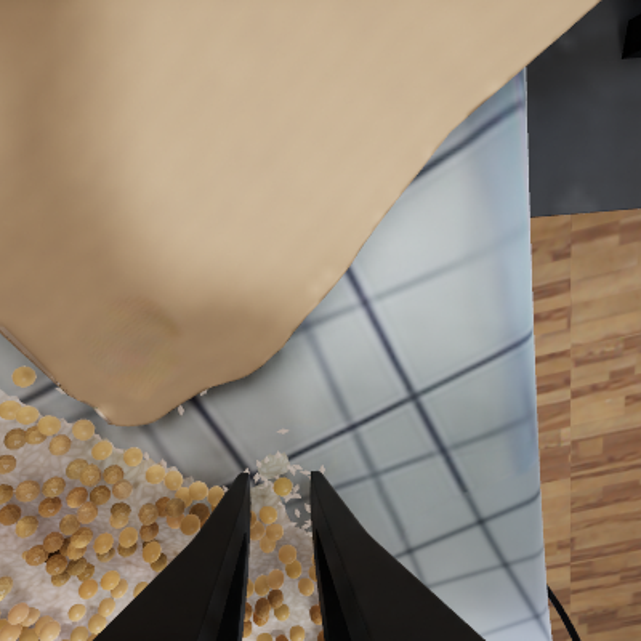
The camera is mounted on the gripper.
1. pointing at the point at <492, 622>: required horizontal and vertical move
Round it. Say it as you would aloud.
nine centimetres to the right / eight centimetres down
2. How much left-right adjustment before the fingers are lined up with the point at <479, 210>? Round it. Say it as you would aloud.
five centimetres to the right
3. In the wrist camera, up or down from the end effector centerline, how far is the point at <479, 210>? Round it. Say it as you would aloud.
eight centimetres up
4. The point at <479, 210>: how far in front of the fingers, along the direction the hand points? Round it. Say it as you would aloud.
one centimetre
